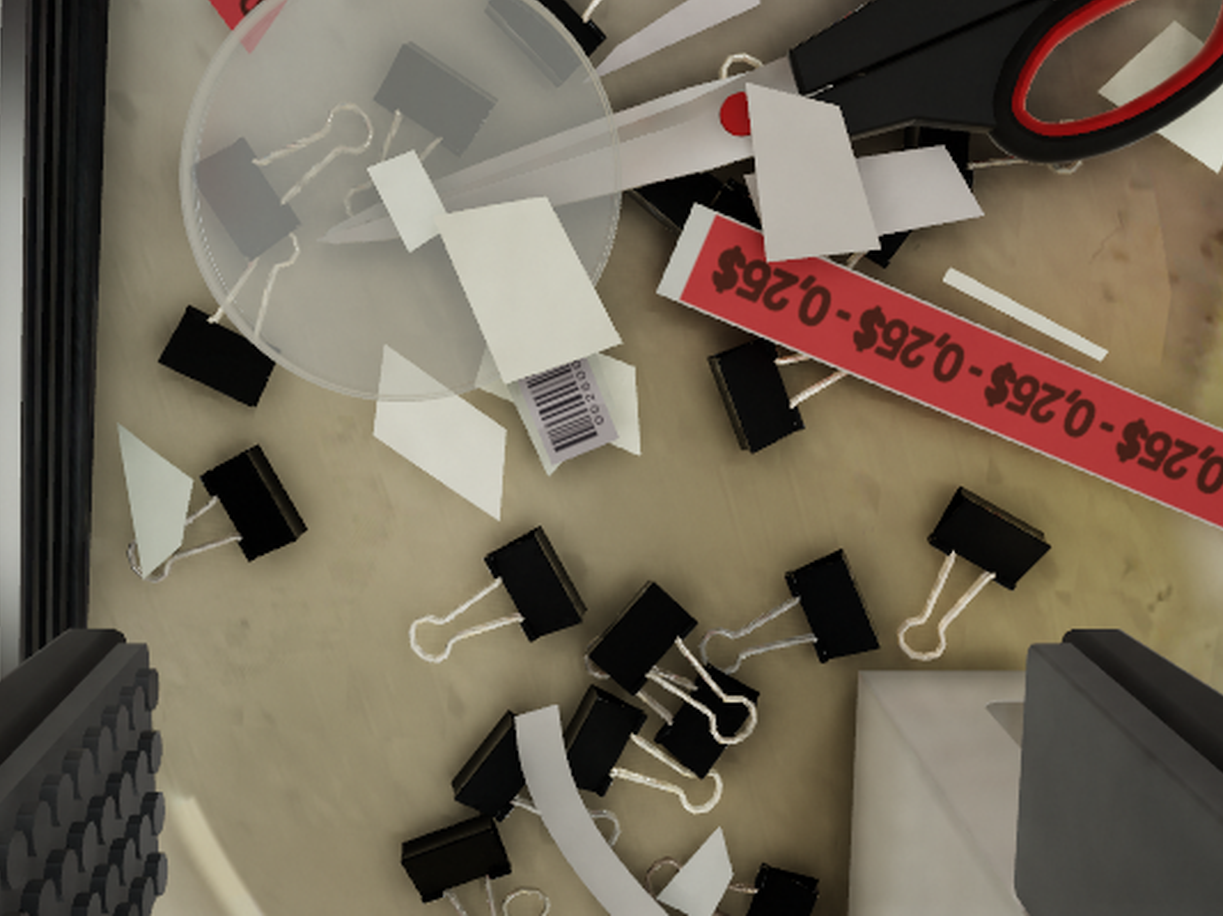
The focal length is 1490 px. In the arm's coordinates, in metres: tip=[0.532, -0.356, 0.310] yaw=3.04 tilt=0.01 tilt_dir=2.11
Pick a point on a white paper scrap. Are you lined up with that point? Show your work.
White paper scrap: at (558, 313)
Where the gripper would land: (559, 369)
Gap right in the picture ≈ -0.001 m
Gap up in the picture ≈ 0.016 m
Picture right, in the arm's axes = (cos(yaw), sin(yaw)) = (cos(3.04), sin(3.04)) = (-0.995, 0.101)
Picture up, in the arm's axes = (-sin(yaw), cos(yaw)) = (-0.101, -0.995)
Move = gap right × picture right + gap up × picture up = -0.001 × (-0.995, 0.101) + 0.016 × (-0.101, -0.995) = (-0.001, -0.016) m
New position = tip + move = (0.532, -0.356) + (-0.001, -0.016) = (0.531, -0.372) m
Length of the move = √((-0.001)² + (-0.016)²) = 0.016 m
Lined up (within 0.02 m)? 0.016 < 0.02, so yes
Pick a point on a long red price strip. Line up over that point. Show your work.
Long red price strip: at (850, 317)
Where the gripper would land: (559, 369)
Gap right in the picture ≈ 0.070 m
Gap up in the picture ≈ 0.013 m
Picture right, in the arm's axes = (cos(yaw), sin(yaw)) = (cos(3.04), sin(3.04)) = (-0.995, 0.101)
Picture up, in the arm's axes = (-sin(yaw), cos(yaw)) = (-0.101, -0.995)
Move = gap right × picture right + gap up × picture up = 0.070 × (-0.995, 0.101) + 0.013 × (-0.101, -0.995) = (-0.071, -0.006) m
New position = tip + move = (0.532, -0.356) + (-0.071, -0.006) = (0.461, -0.362) m
Length of the move = √((-0.071)² + (-0.006)²) = 0.071 m
Lined up already (within 0.02 m)? 0.071 ≥ 0.02, so no
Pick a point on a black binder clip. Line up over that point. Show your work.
Black binder clip: at (1008, 545)
Where the gripper would land: (559, 369)
Gap right in the picture ≈ 0.112 m
Gap up in the picture ≈ -0.044 m
Picture right, in the arm's axes = (cos(yaw), sin(yaw)) = (cos(3.04), sin(3.04)) = (-0.995, 0.101)
Picture up, in the arm's axes = (-sin(yaw), cos(yaw)) = (-0.101, -0.995)
Move = gap right × picture right + gap up × picture up = 0.112 × (-0.995, 0.101) + (-0.044) × (-0.101, -0.995) = (-0.107, 0.055) m
New position = tip + move = (0.532, -0.356) + (-0.107, 0.055) = (0.425, -0.301) m
Length of the move = √((-0.107)² + 0.055²) = 0.120 m
Lined up already (within 0.02 m)? 0.120 ≥ 0.02, so no
